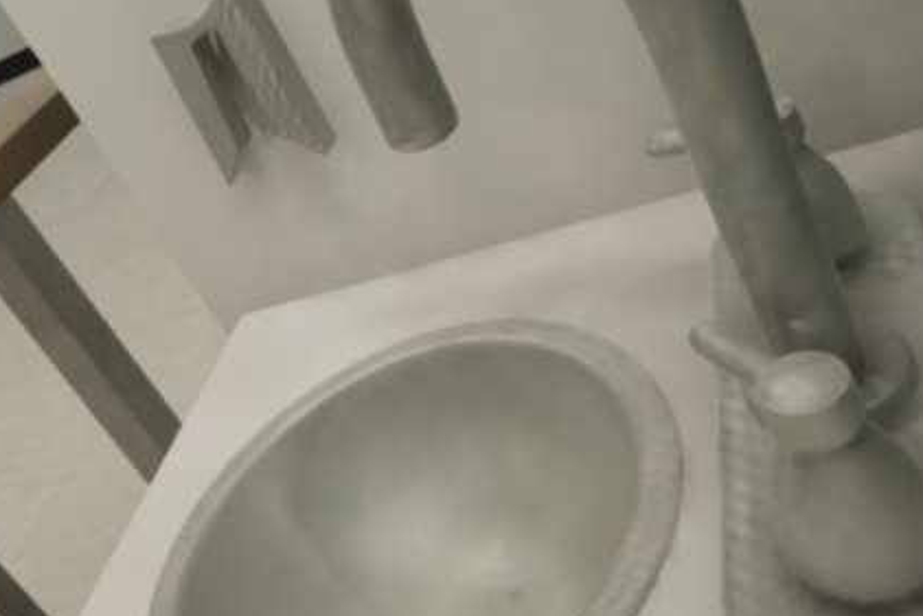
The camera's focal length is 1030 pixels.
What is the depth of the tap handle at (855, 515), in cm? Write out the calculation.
Actual size ≈ 4.8 cm
Opposite edges: (785, 355), (896, 607)
Size in the image = √((896 - 785)² + (607 - 355)²) = 275 px
Distance = focal length · actual size / size in the image = 1030 · 4.8 / 275 = 18.0 cm
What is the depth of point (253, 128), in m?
0.382
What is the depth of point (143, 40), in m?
0.373
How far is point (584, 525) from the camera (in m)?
0.310
